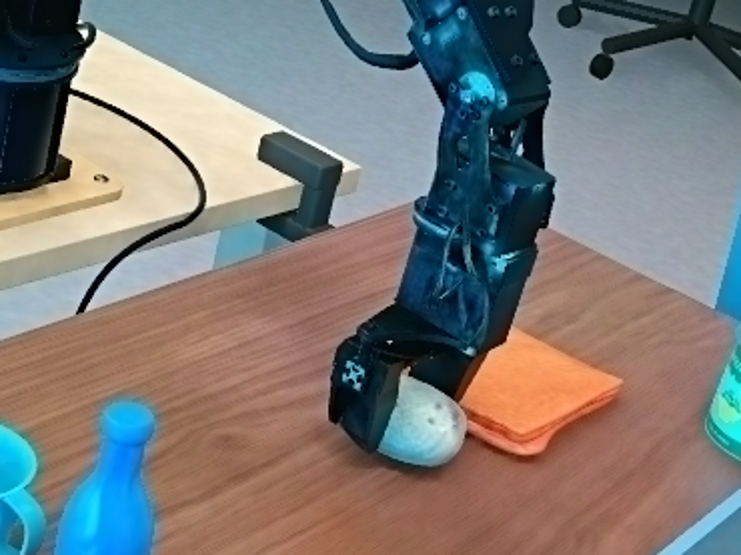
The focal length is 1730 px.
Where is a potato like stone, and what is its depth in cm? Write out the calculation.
Location: (421, 429)
Opposite edges: (414, 462), (437, 391)
Size in the image = sqrt((437 - 414)^2 + (462 - 391)^2) = 75 px
Physical size: about 3.5 cm
Depth = focal length * physical size / size in the image = 1730 * 3.5 / 75 = 80.7 cm
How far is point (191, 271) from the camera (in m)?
2.522
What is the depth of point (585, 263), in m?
1.062
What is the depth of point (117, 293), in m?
2.405
